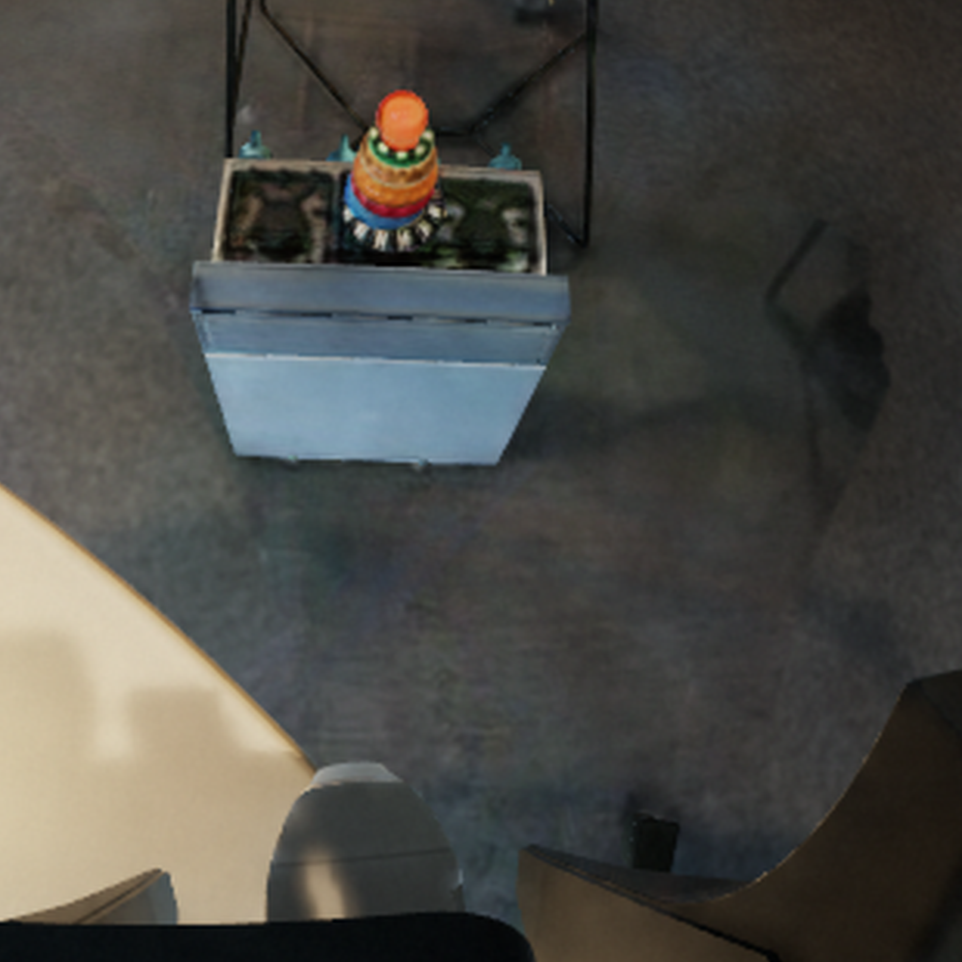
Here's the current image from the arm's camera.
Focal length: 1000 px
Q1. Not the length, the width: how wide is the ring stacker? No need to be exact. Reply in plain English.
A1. The ring stacker is roughly 3 inches across.

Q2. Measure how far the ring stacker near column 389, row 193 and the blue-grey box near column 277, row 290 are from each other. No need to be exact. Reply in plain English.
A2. Taking depth into account, the ring stacker near column 389, row 193 and the blue-grey box near column 277, row 290 are 6 inches apart.

